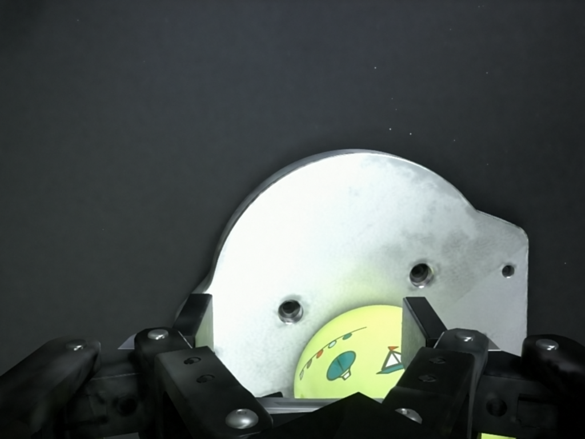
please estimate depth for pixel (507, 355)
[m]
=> 0.160
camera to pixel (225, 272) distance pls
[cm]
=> 32.1
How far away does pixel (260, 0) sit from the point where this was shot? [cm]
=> 31.7
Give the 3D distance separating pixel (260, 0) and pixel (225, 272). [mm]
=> 134
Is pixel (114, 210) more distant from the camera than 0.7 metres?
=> no
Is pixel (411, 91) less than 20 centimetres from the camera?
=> no
